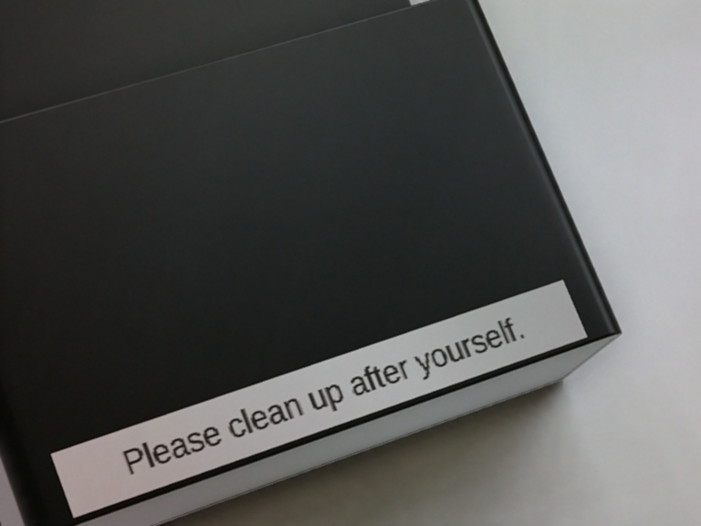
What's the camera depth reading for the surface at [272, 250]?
Depth: 372 millimeters.
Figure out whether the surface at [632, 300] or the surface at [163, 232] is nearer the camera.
Pretty sure it's the surface at [163, 232].
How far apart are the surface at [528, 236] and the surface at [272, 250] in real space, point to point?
About 52 millimeters.
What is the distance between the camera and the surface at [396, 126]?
Roughly 386 millimeters from the viewpoint.
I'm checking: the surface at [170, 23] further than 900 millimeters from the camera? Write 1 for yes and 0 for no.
0
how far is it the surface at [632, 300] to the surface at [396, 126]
About 78 millimeters.
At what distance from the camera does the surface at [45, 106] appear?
I'd say 410 millimeters.
